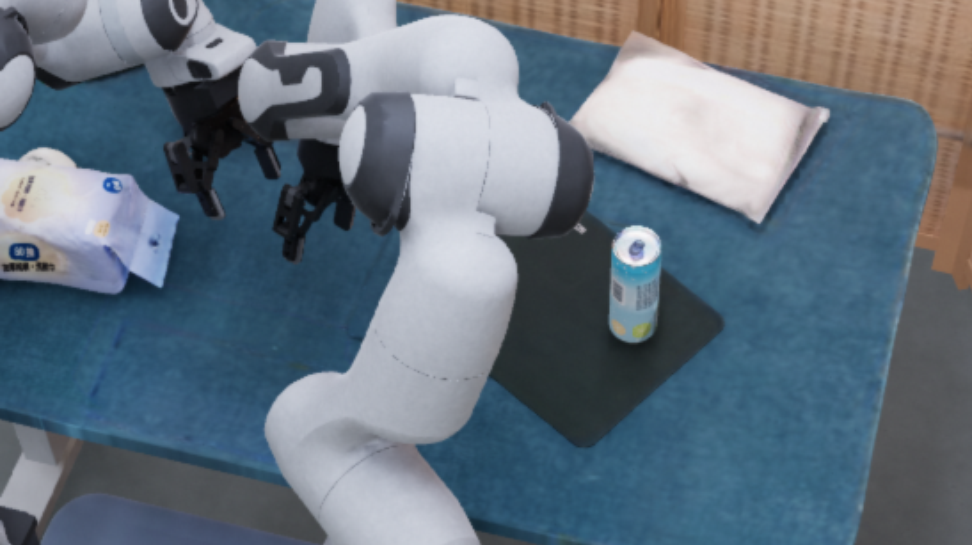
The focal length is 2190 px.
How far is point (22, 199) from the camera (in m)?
2.472
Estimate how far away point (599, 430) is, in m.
2.425
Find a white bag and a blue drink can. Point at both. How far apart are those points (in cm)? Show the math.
White bag: at (665, 128), depth ≈ 263.0 cm
Blue drink can: at (642, 284), depth ≈ 240.3 cm
Gap in the image plane ≈ 19.1 cm
Depth gap = 263.0 - 240.3 = 22.7 cm
Straight-line distance = sqrt(gap in the image plane^2 + depth gap^2) = sqrt(19.1^2 + 22.7^2) = 29.7 cm
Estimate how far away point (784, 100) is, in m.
2.680
